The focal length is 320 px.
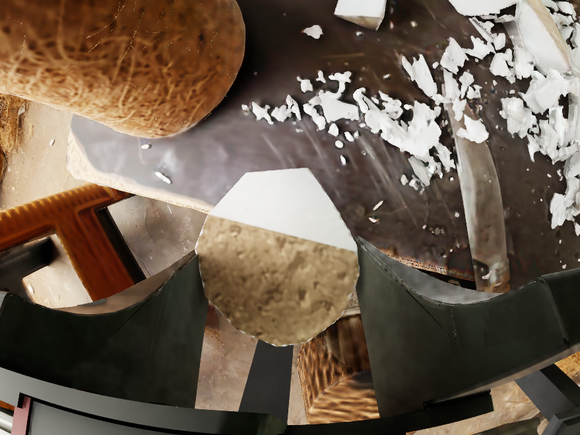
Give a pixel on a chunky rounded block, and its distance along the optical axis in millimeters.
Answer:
[273, 224], 126 millimeters

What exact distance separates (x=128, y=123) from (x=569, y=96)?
31.2cm

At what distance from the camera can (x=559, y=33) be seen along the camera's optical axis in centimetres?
14.5

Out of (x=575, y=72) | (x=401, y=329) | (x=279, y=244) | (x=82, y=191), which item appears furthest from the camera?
(x=82, y=191)

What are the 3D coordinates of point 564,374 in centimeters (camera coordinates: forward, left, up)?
(33.9, -45.5, -25.2)

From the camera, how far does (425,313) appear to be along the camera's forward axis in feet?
0.224

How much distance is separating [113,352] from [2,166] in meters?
1.032

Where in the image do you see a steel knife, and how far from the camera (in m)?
[485,232], 0.194 m

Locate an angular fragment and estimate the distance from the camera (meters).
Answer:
(555, 45), 0.137 meters

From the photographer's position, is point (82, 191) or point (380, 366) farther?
point (82, 191)

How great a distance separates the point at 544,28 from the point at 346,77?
0.478 ft

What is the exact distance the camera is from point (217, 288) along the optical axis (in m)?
0.126

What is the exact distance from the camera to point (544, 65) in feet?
0.532

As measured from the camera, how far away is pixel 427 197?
0.195 meters

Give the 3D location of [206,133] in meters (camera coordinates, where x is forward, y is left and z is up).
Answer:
(0.194, 0.053, 0.054)

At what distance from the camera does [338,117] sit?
0.185 meters

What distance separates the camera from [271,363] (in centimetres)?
38.3

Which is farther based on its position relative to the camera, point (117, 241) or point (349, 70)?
point (117, 241)

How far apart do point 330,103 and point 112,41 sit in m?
0.134

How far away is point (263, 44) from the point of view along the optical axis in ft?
0.604
